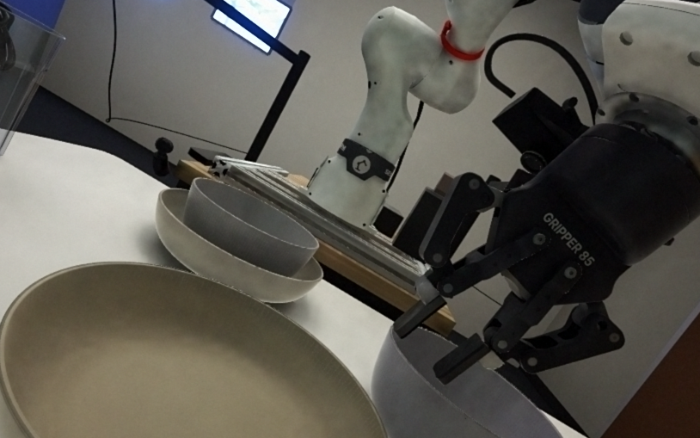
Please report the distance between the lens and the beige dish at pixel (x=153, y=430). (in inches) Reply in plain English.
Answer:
Somewhere near 8.5 inches.
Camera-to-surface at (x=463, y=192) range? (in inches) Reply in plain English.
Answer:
Roughly 9.8 inches from the viewpoint.
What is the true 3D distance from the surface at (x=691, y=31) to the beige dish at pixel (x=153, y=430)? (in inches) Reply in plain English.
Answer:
Close to 12.4 inches.
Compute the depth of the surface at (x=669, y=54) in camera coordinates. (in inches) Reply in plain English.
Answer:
Close to 7.7 inches.
